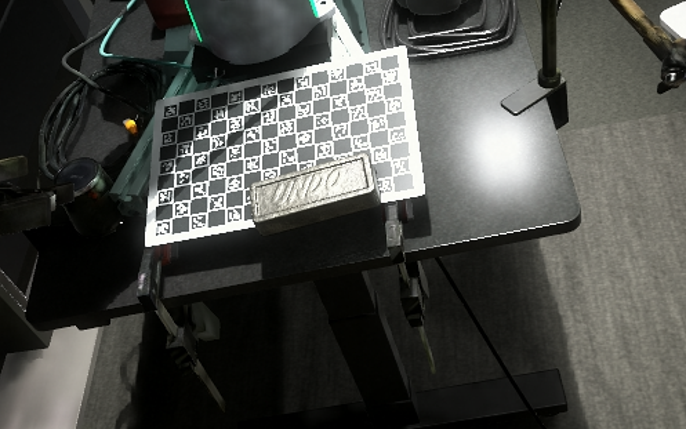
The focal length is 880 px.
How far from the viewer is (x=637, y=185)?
6.006 ft

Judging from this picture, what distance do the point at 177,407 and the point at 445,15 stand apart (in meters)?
1.02

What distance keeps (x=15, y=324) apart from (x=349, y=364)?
0.86m

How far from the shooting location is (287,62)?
1.05 metres

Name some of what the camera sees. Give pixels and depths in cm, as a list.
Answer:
- rectangular block (297, 191): 88.0 cm
- cable coil (511, 8): 109.2 cm
- checkered calibration board (352, 109): 95.1 cm
- metal cup (102, 213): 99.5 cm

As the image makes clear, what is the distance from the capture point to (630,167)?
6.122 ft

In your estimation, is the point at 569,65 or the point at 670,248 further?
the point at 569,65

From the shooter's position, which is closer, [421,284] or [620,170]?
[421,284]

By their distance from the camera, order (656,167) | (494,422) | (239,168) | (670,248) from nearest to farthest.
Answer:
(239,168) < (494,422) < (670,248) < (656,167)

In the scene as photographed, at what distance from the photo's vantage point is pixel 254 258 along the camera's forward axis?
36.93 inches

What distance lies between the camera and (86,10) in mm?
2482

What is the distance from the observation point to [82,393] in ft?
5.98

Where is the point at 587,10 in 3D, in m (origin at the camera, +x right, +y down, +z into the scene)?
(0.619, -0.518, 2.228)

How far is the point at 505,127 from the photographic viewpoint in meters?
0.97

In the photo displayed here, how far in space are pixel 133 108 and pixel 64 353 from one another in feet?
3.06

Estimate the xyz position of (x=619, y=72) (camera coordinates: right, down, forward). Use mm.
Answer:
(645, -332, 2056)

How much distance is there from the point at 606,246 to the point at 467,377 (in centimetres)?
39.3

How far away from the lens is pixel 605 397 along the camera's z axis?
1.55 metres
